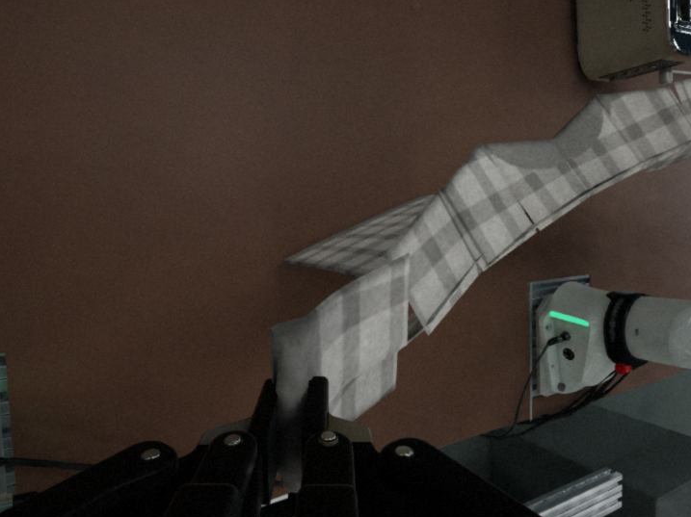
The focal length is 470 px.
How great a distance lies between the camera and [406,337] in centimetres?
24.2

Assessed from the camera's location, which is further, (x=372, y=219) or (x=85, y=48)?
(x=372, y=219)

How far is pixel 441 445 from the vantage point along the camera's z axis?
2.687 ft

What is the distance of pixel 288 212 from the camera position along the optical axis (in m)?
0.66

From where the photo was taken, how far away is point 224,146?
610mm

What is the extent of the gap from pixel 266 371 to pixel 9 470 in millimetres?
309

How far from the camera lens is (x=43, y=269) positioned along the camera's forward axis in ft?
1.69

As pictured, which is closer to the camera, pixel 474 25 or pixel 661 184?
pixel 474 25

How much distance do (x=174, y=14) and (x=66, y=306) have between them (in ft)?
1.23

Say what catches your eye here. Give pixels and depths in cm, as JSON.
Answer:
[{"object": "checkered cloth", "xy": [349, 353], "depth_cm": 19.7}]

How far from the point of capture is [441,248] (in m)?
0.27

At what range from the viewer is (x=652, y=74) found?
1096 millimetres

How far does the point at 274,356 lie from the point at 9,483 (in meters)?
0.54

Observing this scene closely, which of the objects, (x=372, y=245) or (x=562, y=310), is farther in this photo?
(x=562, y=310)

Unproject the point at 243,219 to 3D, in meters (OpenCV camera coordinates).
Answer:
(-0.137, -0.053, 0.626)

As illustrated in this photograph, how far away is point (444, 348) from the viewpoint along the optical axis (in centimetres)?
81.3

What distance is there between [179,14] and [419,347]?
59.6 cm

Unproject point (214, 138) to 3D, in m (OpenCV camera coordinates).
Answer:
(-0.170, -0.156, 0.603)
